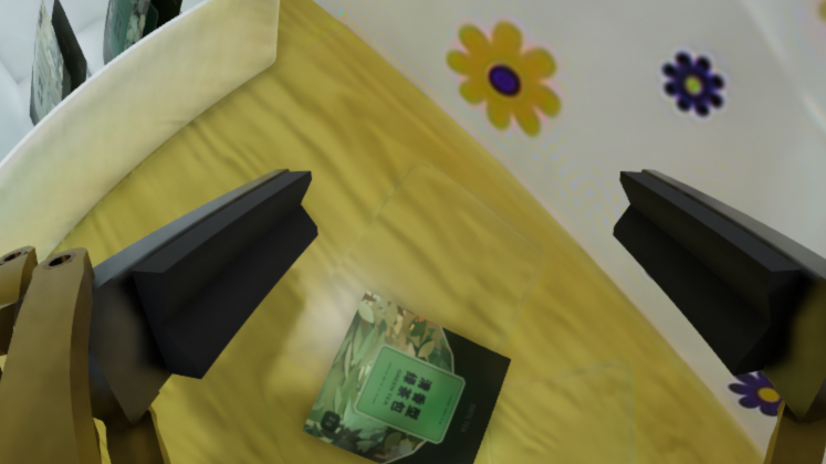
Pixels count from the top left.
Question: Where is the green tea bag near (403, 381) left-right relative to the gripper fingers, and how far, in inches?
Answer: From here, 1.2 in left.

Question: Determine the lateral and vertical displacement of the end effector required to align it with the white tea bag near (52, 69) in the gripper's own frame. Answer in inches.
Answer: Move 8.2 in left and 2.8 in up.

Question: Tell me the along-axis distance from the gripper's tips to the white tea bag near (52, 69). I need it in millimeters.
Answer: Roughly 9 mm.

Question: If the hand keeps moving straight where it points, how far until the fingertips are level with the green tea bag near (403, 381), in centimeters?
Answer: It's 2.3 cm.

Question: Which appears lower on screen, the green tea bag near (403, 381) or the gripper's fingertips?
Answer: In the picture, the green tea bag near (403, 381) appears lower than the gripper's fingertips.

